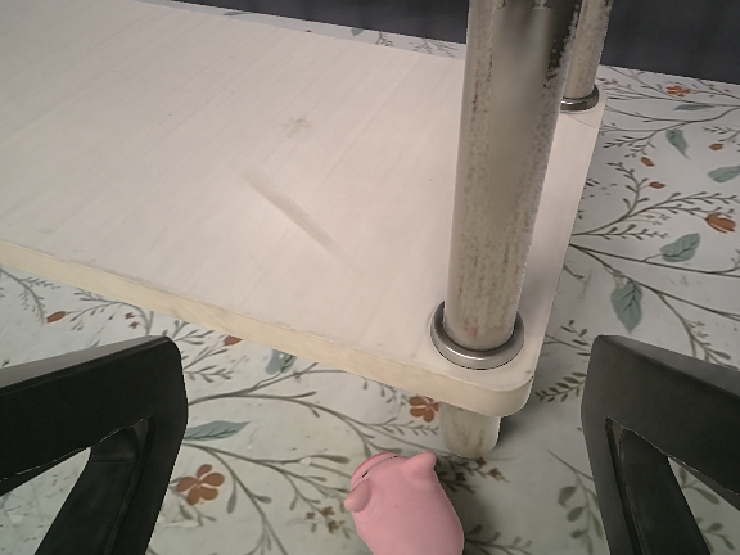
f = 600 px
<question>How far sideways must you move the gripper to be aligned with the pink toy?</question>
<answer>Right by 0.5 cm</answer>
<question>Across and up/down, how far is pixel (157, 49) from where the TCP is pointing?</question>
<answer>Left by 13.7 cm, up by 2.9 cm</answer>
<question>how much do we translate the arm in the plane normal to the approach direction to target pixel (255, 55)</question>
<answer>Left by 8.3 cm, up by 2.6 cm</answer>
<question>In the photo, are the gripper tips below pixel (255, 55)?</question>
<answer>Yes</answer>
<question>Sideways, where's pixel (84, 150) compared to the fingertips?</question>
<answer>Left by 13.9 cm</answer>
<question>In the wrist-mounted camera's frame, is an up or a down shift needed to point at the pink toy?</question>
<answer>Down</answer>
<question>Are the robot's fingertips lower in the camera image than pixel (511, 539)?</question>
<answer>No</answer>
